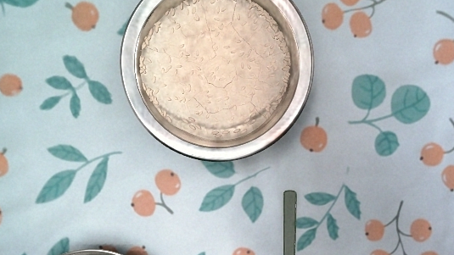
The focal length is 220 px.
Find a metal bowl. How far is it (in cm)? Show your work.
Location: (296, 81)
Edge pixels: (120, 73), (313, 73)
Size in pixels = 313 − 120 = 193 px
Physical size ≈ 13.5 cm
Distance from the camera = focal length × physical size ÷ size in pixels = 220 × 13.5 ÷ 193 = 15.4 cm
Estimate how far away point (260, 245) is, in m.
0.204
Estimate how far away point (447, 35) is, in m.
0.193
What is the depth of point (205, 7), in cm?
16.5
